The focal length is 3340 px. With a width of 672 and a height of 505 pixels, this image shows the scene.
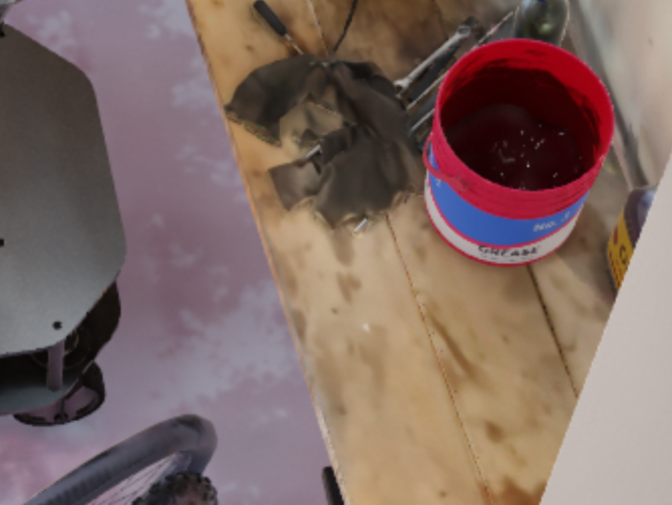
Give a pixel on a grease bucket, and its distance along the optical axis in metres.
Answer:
(495, 129), 3.875 metres

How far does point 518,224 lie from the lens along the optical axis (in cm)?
373.9

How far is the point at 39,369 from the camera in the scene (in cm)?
453.8

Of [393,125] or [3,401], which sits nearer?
[393,125]

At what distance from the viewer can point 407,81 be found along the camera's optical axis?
393.4 cm

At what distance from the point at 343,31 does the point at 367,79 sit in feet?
0.209

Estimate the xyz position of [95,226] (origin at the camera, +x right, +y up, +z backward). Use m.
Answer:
(-0.321, 0.035, -4.450)

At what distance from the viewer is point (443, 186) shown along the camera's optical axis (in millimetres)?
3758

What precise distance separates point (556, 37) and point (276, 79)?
336 millimetres

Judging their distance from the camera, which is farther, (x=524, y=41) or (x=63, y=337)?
(x=63, y=337)

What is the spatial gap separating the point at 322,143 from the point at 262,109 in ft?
0.275

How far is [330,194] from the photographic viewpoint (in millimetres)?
3848

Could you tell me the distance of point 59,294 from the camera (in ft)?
14.422

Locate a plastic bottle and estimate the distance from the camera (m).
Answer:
(526, 25), 3.820 m

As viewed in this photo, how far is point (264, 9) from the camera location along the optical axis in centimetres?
395.6

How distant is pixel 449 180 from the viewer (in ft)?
12.191

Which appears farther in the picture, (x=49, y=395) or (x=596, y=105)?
(x=49, y=395)

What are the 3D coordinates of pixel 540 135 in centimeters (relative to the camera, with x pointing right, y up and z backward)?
(23.7, 13.5, -387.1)

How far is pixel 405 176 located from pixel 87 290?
68.4 centimetres
